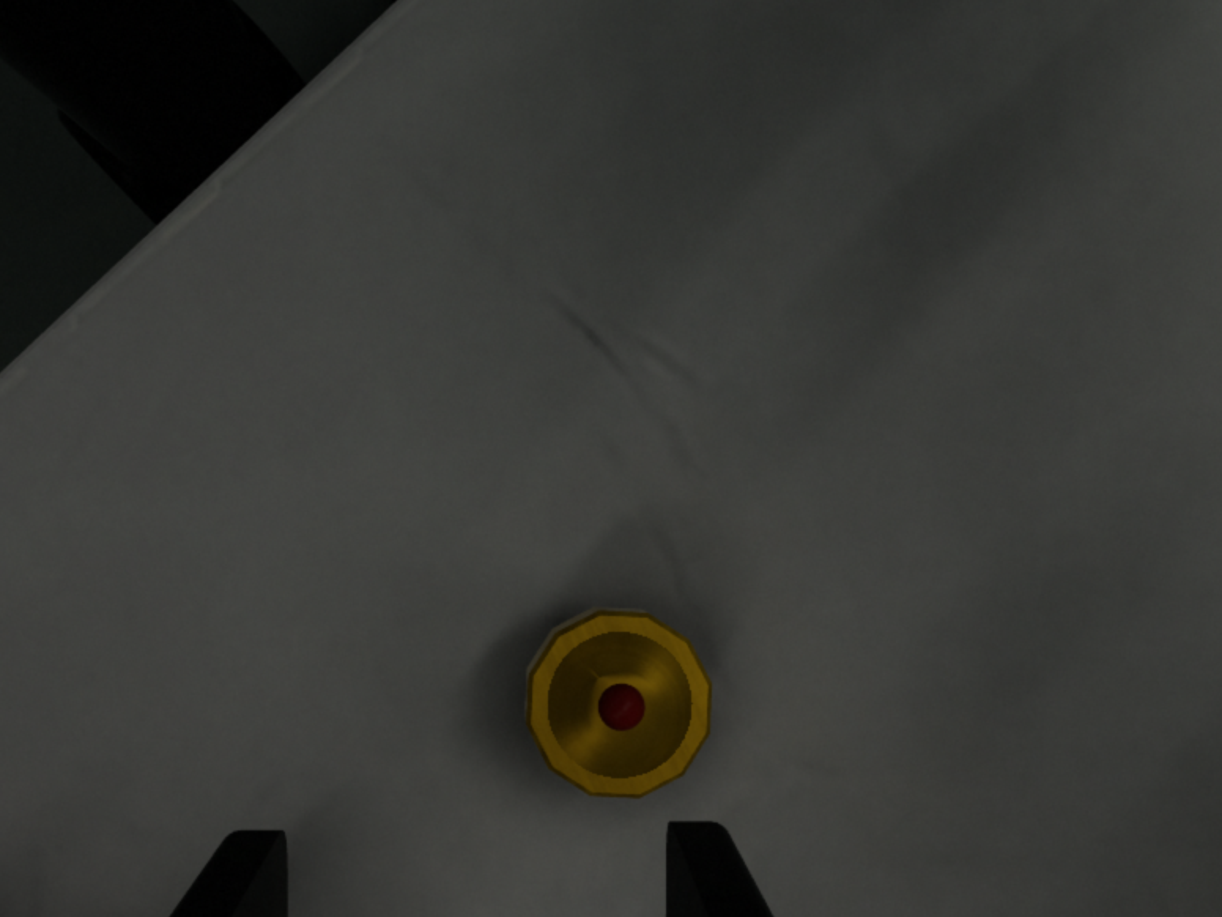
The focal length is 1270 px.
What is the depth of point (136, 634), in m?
0.233
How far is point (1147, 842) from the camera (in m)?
0.234
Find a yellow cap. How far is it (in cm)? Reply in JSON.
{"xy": [588, 711], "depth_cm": 20.7}
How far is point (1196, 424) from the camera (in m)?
0.238
